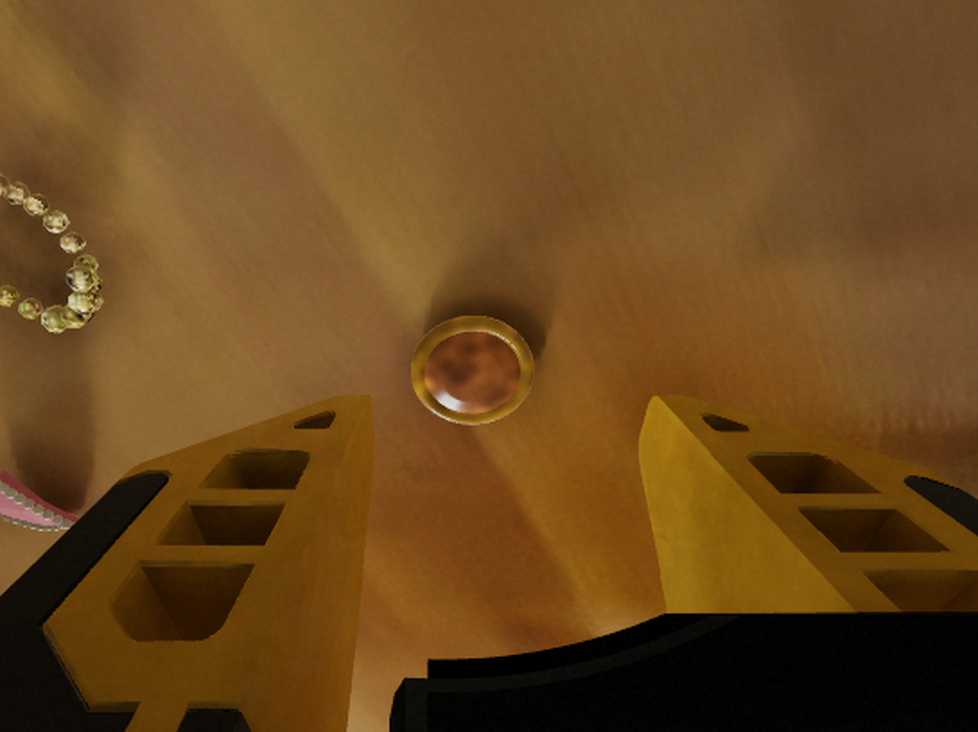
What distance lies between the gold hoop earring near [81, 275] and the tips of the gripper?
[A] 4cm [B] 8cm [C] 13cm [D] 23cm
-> [B]
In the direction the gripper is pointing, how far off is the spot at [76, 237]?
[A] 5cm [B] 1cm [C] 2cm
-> [C]
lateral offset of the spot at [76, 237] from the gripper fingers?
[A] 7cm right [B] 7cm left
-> [B]
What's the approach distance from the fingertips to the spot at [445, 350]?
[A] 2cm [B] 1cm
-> [A]
